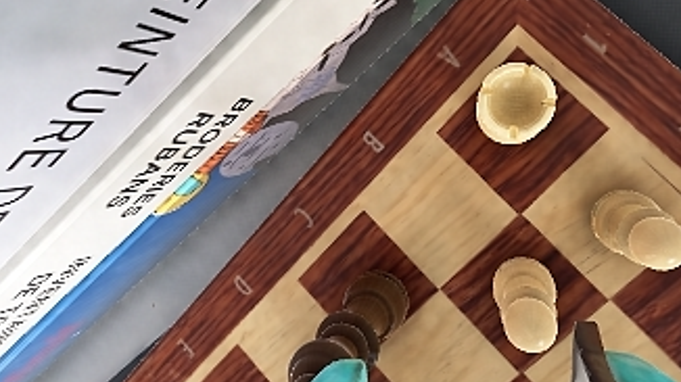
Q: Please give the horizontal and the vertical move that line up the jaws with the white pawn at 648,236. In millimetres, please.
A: right by 32 mm / up by 7 mm
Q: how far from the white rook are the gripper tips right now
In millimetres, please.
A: 43 mm
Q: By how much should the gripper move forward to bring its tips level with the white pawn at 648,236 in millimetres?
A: 22 mm
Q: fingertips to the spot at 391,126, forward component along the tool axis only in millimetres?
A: 66 mm
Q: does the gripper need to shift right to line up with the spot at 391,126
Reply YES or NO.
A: NO
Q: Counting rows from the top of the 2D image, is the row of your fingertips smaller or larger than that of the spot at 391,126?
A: larger
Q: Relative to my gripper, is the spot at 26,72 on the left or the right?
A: left
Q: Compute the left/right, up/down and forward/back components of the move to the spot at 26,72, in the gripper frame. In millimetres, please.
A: left by 68 mm / up by 39 mm / forward by 11 mm
